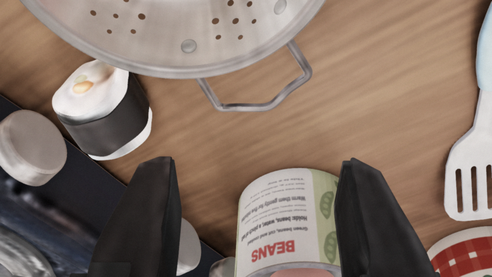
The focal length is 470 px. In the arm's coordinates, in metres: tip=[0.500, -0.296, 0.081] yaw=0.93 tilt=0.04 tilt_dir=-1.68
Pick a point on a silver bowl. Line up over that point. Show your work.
Silver bowl: at (185, 51)
Spot straight below the gripper: (259, 58)
Gap right in the image ≈ -0.024 m
Gap up in the image ≈ 0.024 m
Image right, in the arm's axes = (cos(yaw), sin(yaw)) = (cos(0.93), sin(0.93)) = (0.598, 0.802)
Image up, in the arm's axes = (-sin(yaw), cos(yaw)) = (-0.802, 0.598)
Move = gap right × image right + gap up × image up = -0.024 × (0.598, 0.802) + 0.024 × (-0.802, 0.598) = (-0.034, -0.005) m
Target = tip + move = (0.500, -0.296) + (-0.034, -0.005) = (0.466, -0.301) m
Length of the move = √((-0.034)² + (-0.005)²) = 0.034 m
Lined up to begin with (within 0.02 m)? 0.034 ≥ 0.02, so no
